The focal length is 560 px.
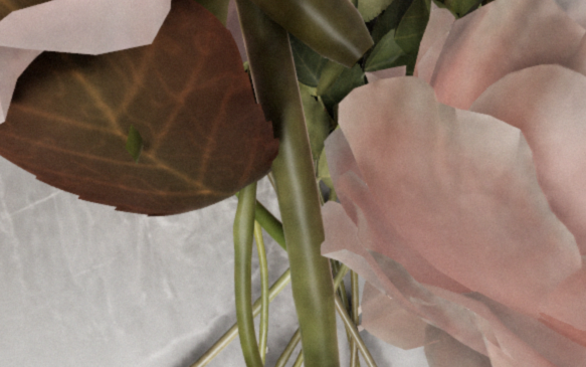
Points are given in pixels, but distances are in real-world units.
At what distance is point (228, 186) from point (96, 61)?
2.7cm

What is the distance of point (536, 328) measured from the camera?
65mm

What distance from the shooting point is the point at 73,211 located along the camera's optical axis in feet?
0.907

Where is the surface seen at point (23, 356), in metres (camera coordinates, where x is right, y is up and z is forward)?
(-0.126, -0.081, 0.270)

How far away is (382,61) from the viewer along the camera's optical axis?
0.889 feet

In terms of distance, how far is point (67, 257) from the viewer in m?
0.275

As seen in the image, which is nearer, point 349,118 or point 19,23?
point 19,23

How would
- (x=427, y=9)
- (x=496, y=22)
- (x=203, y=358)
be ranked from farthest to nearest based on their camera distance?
(x=203, y=358) → (x=427, y=9) → (x=496, y=22)

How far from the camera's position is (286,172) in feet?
0.210

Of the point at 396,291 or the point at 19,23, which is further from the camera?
the point at 396,291

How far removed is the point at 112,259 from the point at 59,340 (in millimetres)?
44

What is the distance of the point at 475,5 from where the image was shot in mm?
265

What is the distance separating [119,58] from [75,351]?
0.868 feet

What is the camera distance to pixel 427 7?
252 mm

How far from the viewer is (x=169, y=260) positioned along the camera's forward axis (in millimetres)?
282

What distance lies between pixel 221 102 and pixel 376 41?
9.60 inches

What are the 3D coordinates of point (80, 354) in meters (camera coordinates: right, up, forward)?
(-0.101, -0.081, 0.274)

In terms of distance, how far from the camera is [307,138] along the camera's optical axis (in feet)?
0.210

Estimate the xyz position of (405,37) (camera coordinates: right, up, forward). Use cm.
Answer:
(5.3, 6.9, 26.0)

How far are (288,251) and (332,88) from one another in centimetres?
21.5

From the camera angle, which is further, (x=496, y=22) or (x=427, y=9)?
(x=427, y=9)

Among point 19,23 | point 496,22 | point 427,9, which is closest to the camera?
point 19,23
